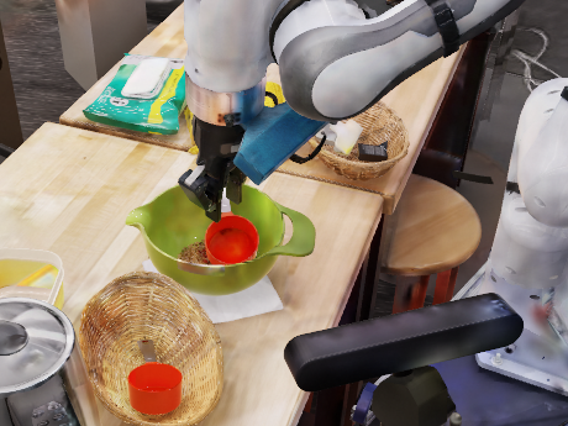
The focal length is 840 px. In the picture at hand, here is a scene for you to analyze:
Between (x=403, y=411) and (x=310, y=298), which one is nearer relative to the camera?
(x=403, y=411)

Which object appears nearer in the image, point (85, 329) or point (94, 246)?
point (85, 329)

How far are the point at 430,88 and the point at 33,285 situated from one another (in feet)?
2.74

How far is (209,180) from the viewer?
3.294 feet

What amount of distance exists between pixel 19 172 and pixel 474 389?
778 mm

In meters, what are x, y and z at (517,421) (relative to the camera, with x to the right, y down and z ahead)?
(0.331, 0.295, 1.189)

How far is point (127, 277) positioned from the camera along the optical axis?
3.371 feet

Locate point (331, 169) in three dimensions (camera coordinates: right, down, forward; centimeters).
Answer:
(7.6, -6.9, 135.9)

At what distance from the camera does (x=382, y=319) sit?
1.990 ft

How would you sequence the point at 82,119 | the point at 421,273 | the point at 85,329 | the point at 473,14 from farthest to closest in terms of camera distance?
the point at 421,273 → the point at 82,119 → the point at 85,329 → the point at 473,14

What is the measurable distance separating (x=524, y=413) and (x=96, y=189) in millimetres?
716

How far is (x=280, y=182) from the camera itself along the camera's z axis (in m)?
1.33

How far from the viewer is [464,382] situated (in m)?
1.24

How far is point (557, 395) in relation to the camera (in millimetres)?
1229

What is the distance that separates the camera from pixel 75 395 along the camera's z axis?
2.437 ft

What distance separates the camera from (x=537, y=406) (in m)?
1.21

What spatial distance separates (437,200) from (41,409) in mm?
1254
